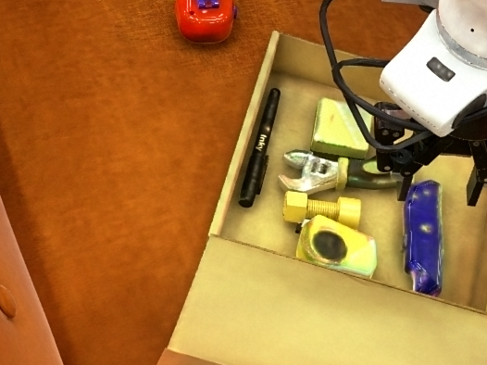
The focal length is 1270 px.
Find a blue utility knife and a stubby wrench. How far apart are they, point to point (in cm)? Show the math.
Blue utility knife: pixel (425, 194), depth ≈ 114.6 cm
Stubby wrench: pixel (315, 171), depth ≈ 114.3 cm
Offset in the image plane ≈ 10.1 cm
Depth offset = 114.6 - 114.3 = 0.3 cm
Straight-line distance = sqrt(offset in the image plane^2 + depth offset^2) = sqrt(10.1^2 + 0.3^2) = 10.1 cm
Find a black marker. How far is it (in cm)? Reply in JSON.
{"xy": [259, 150], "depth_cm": 114.5}
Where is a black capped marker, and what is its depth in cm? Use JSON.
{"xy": [252, 177], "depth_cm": 112.7}
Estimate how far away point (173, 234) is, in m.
1.105
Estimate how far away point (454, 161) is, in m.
1.196
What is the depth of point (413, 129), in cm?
90.2
